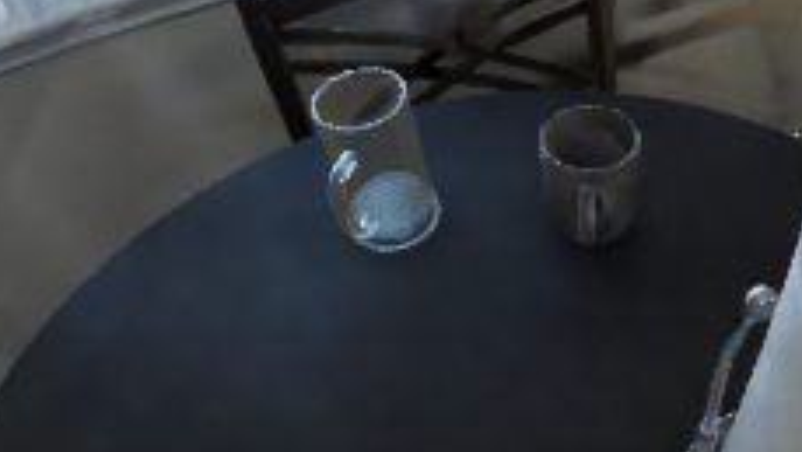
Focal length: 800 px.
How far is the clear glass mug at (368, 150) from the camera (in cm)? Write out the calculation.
True size: about 17.3 cm
Edges: (346, 72), (397, 248)
Size in pixels = sqrt((397 - 346)^2 + (248 - 72)^2) = 183 px
Distance = focal length * true size / size in pixels = 800 * 17.3 / 183 = 75.6 cm
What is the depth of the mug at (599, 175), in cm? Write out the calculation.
True size: about 8.2 cm
Edges: (542, 175), (637, 175)
Size in pixels = 637 - 542 = 95 px
Distance = focal length * true size / size in pixels = 800 * 8.2 / 95 = 69.1 cm
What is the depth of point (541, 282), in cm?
71.3
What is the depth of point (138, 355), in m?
0.763
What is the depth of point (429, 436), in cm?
63.8
